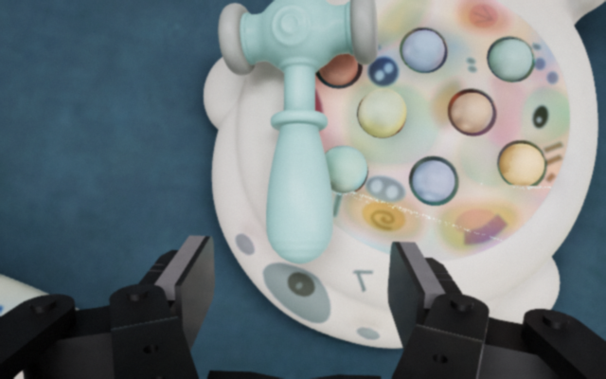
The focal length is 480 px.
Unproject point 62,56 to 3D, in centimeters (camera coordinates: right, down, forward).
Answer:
(-15.1, -8.3, 29.8)

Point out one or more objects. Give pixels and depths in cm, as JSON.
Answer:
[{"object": "green toy hammer", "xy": [307, 180], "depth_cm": 20.6}]

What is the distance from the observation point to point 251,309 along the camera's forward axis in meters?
0.276

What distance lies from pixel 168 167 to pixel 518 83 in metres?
0.201

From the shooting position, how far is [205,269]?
14.3 cm

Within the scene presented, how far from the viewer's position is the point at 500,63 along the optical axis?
24.1 cm

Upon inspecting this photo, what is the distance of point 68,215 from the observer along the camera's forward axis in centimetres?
28.4

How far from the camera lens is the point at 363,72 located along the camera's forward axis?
0.244 meters

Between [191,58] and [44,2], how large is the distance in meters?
0.103

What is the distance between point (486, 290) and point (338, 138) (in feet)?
0.344

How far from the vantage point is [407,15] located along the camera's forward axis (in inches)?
9.80

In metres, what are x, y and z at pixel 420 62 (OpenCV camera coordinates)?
(0.060, -0.064, 0.241)

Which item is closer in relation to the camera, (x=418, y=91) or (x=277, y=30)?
(x=277, y=30)

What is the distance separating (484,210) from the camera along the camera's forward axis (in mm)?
234

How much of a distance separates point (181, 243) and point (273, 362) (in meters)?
0.087

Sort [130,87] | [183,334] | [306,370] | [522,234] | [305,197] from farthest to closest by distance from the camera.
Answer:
[130,87]
[306,370]
[522,234]
[305,197]
[183,334]

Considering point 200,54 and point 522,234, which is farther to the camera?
point 200,54

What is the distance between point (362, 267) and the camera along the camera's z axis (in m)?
0.231
